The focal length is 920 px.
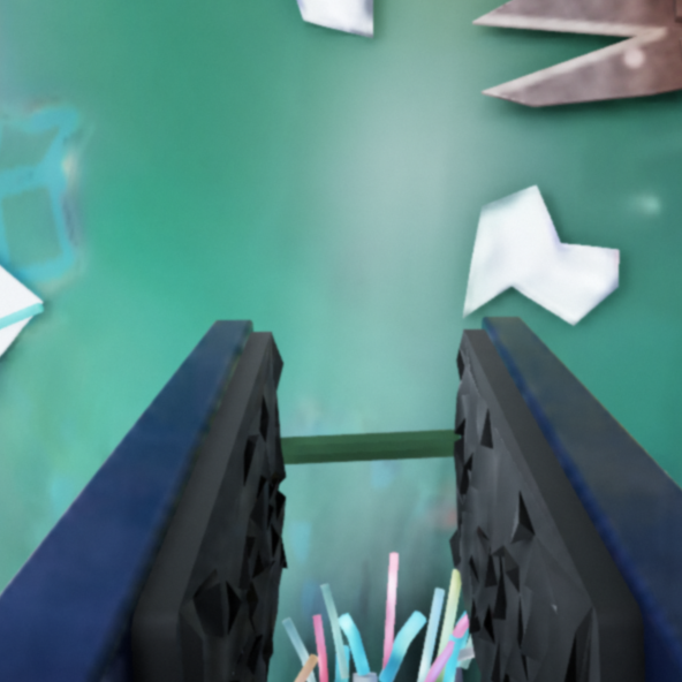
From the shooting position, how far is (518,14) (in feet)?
0.534

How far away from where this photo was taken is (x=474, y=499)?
7.8cm

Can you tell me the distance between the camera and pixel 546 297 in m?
0.163

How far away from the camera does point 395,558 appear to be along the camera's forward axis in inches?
5.46

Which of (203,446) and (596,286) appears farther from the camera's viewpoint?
(596,286)

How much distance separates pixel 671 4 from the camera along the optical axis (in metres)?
0.161

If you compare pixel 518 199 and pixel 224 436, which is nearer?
pixel 224 436

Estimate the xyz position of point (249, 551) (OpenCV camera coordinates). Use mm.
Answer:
(-6, 14, 63)

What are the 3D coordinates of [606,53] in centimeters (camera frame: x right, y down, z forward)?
(4.6, -5.0, 16.0)

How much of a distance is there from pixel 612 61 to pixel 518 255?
1.45 inches

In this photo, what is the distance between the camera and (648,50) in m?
0.159

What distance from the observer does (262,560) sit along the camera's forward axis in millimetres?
71

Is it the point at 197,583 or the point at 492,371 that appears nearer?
the point at 197,583

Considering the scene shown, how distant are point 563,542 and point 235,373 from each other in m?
0.035

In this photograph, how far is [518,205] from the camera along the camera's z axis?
0.535 ft

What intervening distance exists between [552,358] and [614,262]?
3.72 inches
